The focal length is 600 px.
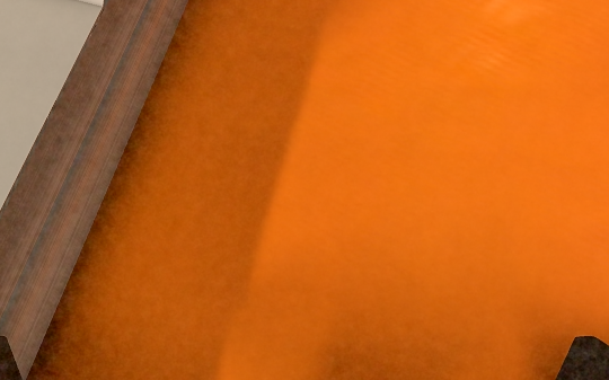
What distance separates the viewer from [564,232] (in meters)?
0.144

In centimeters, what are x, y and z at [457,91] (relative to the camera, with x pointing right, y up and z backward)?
(3.9, 2.5, -15.8)

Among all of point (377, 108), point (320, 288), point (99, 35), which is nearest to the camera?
point (99, 35)

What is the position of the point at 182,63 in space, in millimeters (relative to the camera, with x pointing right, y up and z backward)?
(-32, 33, -155)

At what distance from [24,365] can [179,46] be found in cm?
8.7

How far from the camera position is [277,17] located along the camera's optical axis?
164 millimetres

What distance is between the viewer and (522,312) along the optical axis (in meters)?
0.135

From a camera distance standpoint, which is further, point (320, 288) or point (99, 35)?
point (320, 288)

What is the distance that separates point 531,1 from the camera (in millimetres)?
173

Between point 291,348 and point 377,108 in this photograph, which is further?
point 377,108

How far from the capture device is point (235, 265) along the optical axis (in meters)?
0.133

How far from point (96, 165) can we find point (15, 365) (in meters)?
0.045

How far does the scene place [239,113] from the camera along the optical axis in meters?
0.150

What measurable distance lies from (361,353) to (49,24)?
0.298 ft

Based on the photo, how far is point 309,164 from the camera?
0.146 m

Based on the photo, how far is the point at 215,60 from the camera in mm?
156

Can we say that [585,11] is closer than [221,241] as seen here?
No

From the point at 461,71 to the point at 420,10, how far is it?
22mm

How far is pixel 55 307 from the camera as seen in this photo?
4.92 inches

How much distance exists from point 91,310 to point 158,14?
0.231 feet

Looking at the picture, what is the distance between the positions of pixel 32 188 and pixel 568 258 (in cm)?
11.6

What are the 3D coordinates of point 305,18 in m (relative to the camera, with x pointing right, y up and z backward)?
(0.000, 0.047, -0.164)

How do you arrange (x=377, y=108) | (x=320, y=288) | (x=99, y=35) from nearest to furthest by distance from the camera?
(x=99, y=35), (x=320, y=288), (x=377, y=108)
